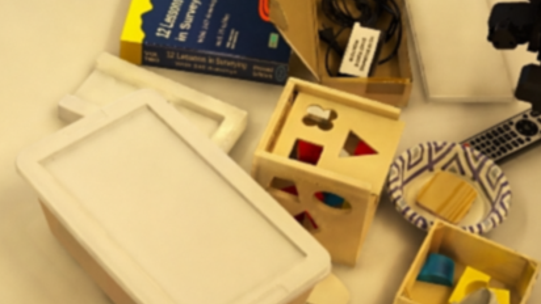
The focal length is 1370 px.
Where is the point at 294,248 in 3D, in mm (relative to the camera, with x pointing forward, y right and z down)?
(1503, 26, 106)

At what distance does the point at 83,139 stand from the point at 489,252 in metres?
0.49

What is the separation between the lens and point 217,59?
1.81 m

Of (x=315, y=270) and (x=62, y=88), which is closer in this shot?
(x=315, y=270)

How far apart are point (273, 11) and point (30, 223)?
396 mm

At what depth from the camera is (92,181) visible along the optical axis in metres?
1.54

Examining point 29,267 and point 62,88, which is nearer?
point 29,267

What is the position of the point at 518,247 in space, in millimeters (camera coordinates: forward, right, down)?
(1687, 301, 116)

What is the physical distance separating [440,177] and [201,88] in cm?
33.8

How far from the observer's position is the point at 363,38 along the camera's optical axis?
1.86 meters

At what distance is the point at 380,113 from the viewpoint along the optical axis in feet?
5.35

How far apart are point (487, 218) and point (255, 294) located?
37.3 cm

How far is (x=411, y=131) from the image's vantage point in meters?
1.80

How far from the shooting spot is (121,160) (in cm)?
156.5

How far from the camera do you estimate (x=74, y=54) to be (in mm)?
1841

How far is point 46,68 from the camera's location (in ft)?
5.96

